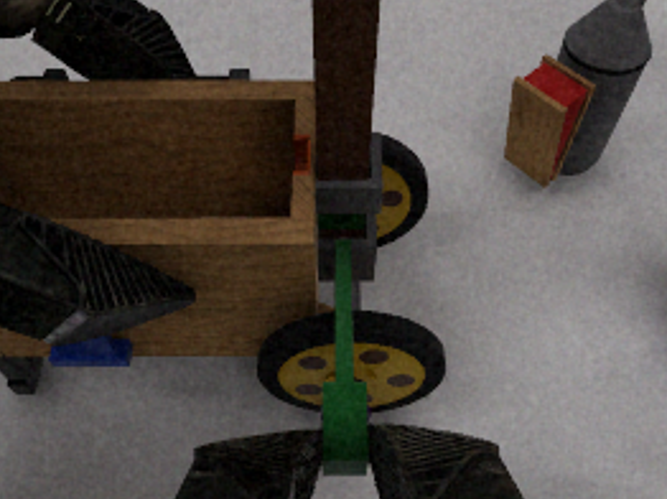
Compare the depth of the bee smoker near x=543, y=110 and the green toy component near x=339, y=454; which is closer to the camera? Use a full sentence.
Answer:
The nearer to the camera, of the bee smoker near x=543, y=110 and the green toy component near x=339, y=454, is the green toy component.
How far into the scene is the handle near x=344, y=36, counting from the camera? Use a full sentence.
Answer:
The range from the camera to the handle near x=344, y=36 is 0.183 meters.
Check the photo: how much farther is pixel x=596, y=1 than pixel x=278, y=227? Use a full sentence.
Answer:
Measured from the camera, pixel x=596, y=1 sits behind pixel x=278, y=227 by 0.286 meters.
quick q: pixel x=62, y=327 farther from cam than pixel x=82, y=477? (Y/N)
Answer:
N
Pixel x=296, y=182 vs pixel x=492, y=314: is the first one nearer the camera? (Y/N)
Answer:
Y
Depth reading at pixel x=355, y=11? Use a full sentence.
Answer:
The estimated depth of pixel x=355, y=11 from the camera is 0.178 meters.
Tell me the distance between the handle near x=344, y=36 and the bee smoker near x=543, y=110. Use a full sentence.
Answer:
As the crow flies, the handle near x=344, y=36 to the bee smoker near x=543, y=110 is 0.177 meters.
